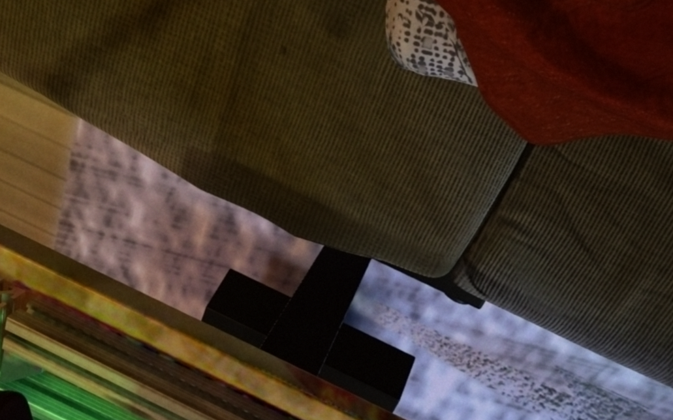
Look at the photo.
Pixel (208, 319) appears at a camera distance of 1219 millimetres.
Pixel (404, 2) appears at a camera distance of 538 millimetres.
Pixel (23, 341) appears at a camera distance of 520 millimetres.
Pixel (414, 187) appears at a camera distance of 704 millimetres.
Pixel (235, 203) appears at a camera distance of 781 millimetres.
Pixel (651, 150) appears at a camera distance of 664 millimetres.
